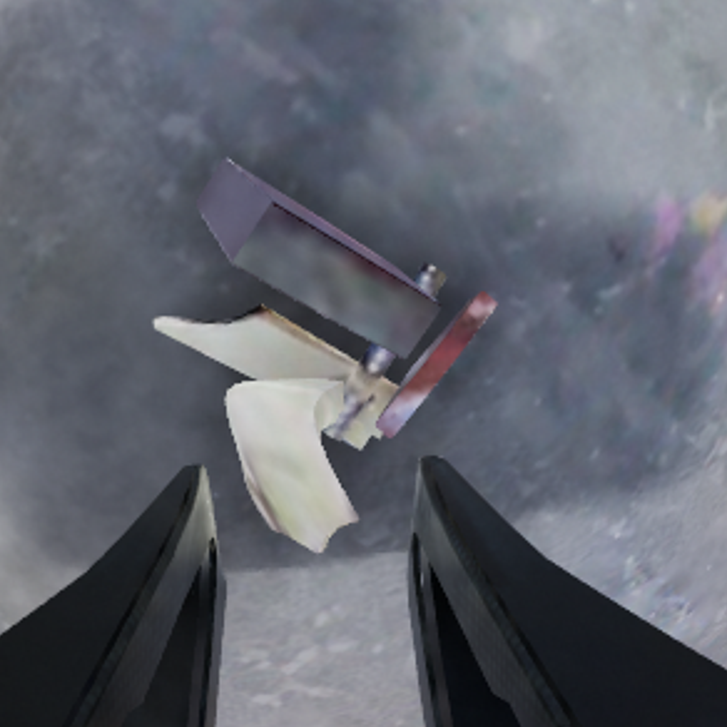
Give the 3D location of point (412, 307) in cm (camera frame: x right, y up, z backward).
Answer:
(0.7, 0.8, -8.8)

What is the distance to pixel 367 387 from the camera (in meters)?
0.11

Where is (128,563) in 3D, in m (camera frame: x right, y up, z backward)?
(-0.026, -0.024, -0.066)

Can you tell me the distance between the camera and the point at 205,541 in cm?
8.7

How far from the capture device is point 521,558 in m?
0.07

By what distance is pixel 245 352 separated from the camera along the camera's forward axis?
0.11 meters

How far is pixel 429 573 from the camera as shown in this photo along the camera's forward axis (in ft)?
0.31

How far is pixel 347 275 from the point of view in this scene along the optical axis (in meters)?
0.08

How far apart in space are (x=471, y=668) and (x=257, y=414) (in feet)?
0.17

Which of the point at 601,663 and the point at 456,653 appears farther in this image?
the point at 456,653

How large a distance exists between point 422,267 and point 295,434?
0.117 ft

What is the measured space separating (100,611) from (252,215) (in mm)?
50

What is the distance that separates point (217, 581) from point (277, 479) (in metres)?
0.02

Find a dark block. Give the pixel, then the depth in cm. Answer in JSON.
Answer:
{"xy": [292, 255], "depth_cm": 7.7}

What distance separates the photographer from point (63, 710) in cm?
4.2

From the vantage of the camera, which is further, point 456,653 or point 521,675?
point 456,653

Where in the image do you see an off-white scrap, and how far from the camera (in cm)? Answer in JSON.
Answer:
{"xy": [300, 489], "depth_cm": 10.0}

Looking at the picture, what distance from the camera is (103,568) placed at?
6.5 cm
